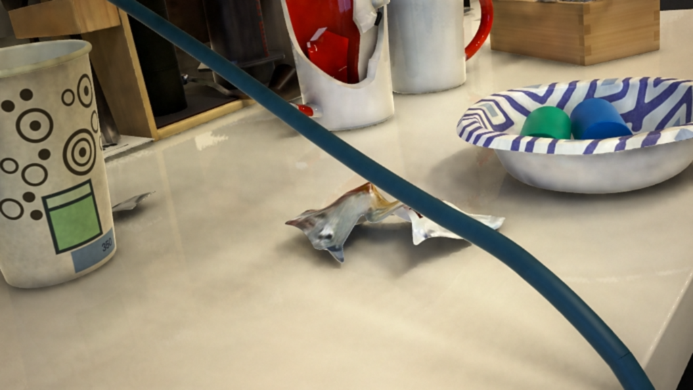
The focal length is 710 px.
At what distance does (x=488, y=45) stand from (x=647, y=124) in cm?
45.7

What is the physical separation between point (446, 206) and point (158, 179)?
0.32 metres

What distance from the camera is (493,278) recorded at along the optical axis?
0.31m

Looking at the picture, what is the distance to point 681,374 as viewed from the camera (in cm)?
28.9

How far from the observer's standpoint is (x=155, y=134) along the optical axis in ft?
2.09

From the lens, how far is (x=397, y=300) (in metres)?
0.30

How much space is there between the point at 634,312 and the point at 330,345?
0.12m

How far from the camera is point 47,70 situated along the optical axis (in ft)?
1.09

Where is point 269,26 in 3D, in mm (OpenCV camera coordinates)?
(-92, -199, 834)

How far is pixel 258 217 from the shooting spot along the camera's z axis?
423 mm

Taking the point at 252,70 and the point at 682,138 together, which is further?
the point at 252,70

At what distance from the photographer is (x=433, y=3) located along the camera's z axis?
2.103 ft

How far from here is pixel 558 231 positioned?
1.133 ft

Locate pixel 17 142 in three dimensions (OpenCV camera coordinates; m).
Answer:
(-0.155, -0.025, 0.333)

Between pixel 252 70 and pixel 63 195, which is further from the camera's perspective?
pixel 252 70

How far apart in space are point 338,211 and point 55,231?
0.14 metres

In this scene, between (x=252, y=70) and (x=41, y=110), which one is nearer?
(x=41, y=110)
